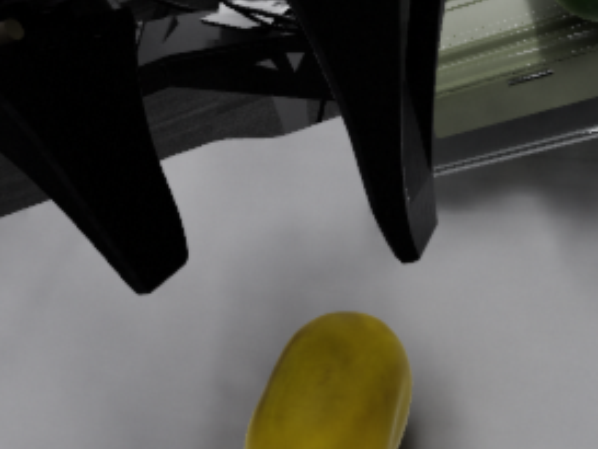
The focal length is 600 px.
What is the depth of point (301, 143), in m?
0.365
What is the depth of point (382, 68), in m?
0.107
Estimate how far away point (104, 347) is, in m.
0.288
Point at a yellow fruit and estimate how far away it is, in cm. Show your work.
Location: (355, 417)
Edges: (260, 397), (398, 447)
Size in the image = √((398 − 260)² + (447 − 397)²) = 147 px
Real size ≈ 4.3 cm
Distance from the camera = focal length × real size ÷ size in the image = 600 × 4.3 ÷ 147 = 17.6 cm
